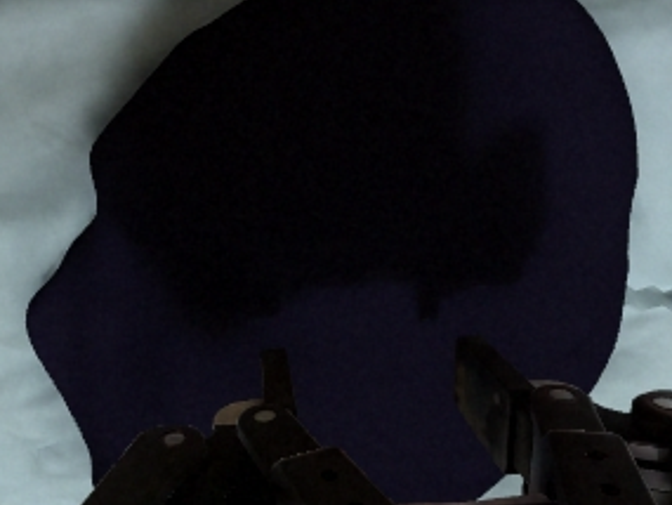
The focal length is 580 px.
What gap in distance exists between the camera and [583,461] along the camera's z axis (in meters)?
0.09

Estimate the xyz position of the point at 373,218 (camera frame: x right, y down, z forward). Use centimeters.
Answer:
(1.1, -1.0, 18.9)

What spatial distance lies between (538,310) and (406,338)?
4.7cm

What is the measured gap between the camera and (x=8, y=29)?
247mm

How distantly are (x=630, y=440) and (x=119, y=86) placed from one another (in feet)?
0.75

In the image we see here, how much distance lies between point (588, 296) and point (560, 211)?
33 mm

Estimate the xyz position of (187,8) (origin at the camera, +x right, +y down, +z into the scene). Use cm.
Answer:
(-6.4, -10.2, 25.0)

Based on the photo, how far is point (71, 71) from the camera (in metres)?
0.25

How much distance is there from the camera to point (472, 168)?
0.20 meters

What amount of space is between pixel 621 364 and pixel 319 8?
0.24m

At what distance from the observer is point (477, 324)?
209 millimetres

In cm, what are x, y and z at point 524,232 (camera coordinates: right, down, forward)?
(6.3, -0.6, 20.7)

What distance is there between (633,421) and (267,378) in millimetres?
79

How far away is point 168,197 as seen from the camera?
0.636 feet

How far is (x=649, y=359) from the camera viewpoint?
32.2 cm

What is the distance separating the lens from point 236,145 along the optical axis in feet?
0.62

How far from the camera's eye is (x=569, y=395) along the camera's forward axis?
12.5 cm
